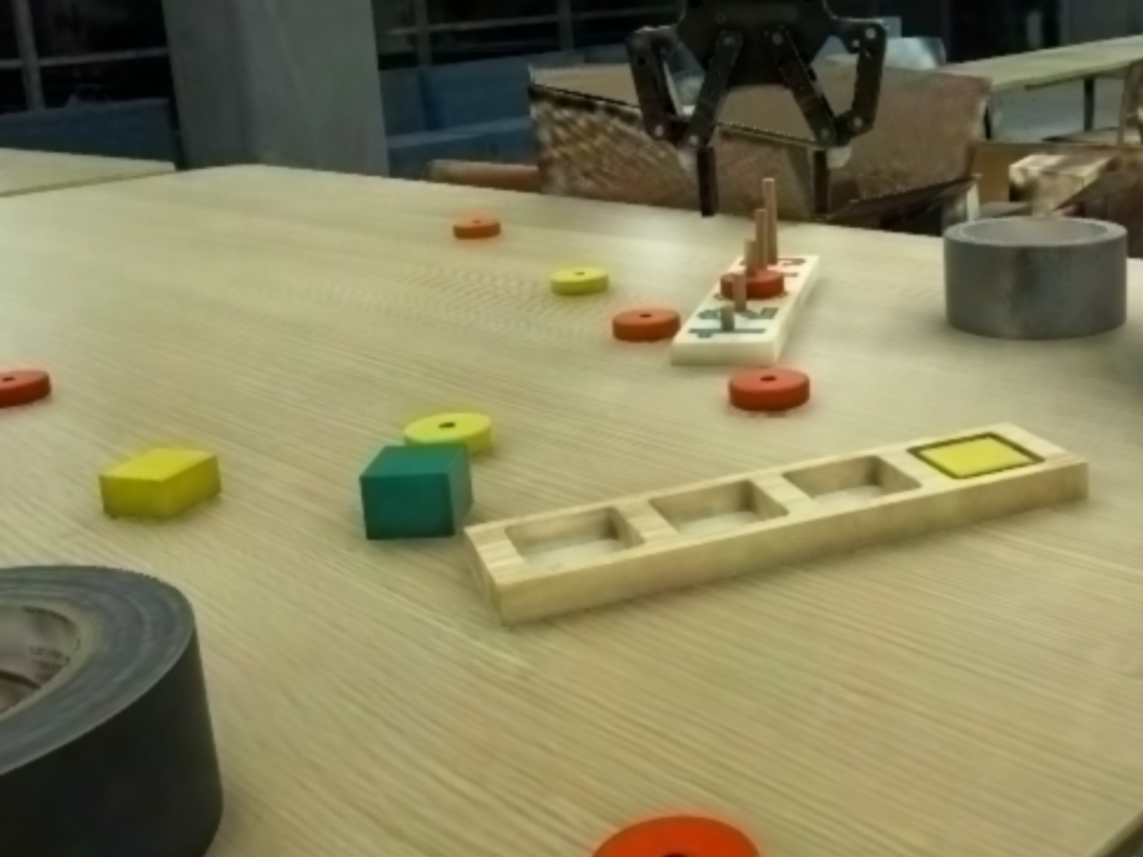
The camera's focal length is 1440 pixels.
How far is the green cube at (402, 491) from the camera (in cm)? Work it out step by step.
Actual size ≈ 4.2 cm
Opposite edges: (361, 493), (471, 488)
Apparent size = sqrt((471 - 361)^2 + (493 - 488)^2) = 110 px
Depth = focal length * actual size / apparent size = 1440 * 4.2 / 110 = 55.0 cm
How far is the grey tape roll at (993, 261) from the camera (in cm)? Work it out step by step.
Actual size ≈ 9.3 cm
Opposite edges: (943, 278), (1125, 278)
Apparent size = 1125 - 943 = 182 px
Depth = focal length * actual size / apparent size = 1440 * 9.3 / 182 = 73.6 cm
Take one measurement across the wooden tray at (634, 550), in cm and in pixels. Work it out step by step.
Actual size ≈ 21.7 cm
Opposite edges: (474, 578), (1079, 457)
Apparent size = sqrt((1079 - 474)^2 + (578 - 457)^2) = 617 px
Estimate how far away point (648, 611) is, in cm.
44.7
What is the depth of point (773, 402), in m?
0.637
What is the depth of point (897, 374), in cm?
68.8
